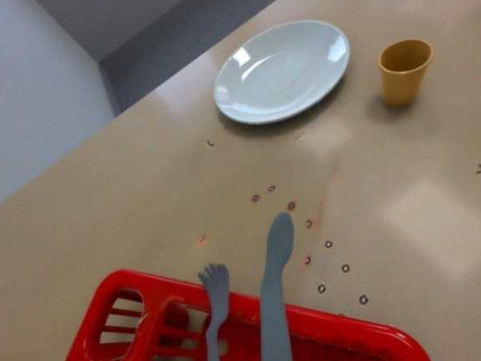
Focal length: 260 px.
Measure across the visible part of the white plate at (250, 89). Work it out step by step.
Actual span ~ 19.5 cm
Opposite edges: (216, 104), (347, 39)
Span in pixels = sqrt((347 - 216)**2 + (104 - 39)**2) = 146 px
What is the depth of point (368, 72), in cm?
33.1
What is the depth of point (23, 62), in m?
1.172
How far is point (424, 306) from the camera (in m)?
0.208
